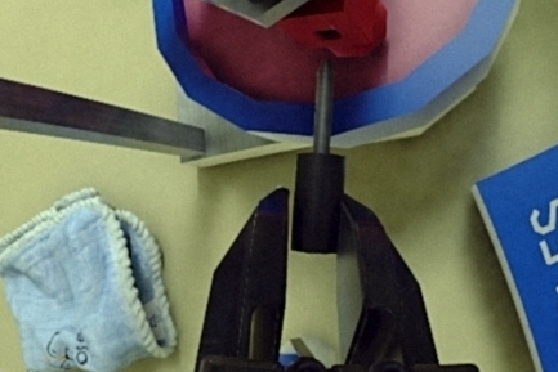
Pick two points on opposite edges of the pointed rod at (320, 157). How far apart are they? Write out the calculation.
True span: about 5.6 cm
Edges: (314, 253), (328, 59)
Span in the image = sqrt((328 - 314)^2 + (253 - 59)^2) = 195 px
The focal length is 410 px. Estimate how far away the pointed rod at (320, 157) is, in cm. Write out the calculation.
Depth = focal length * true span / span in the image = 410 * 5.6 / 195 = 11.8 cm
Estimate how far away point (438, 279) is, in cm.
19.9
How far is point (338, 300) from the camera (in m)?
0.106
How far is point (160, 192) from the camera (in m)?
0.267
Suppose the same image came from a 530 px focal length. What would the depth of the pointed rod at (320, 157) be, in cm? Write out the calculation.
Depth = focal length * true span / span in the image = 530 * 5.6 / 195 = 15.2 cm
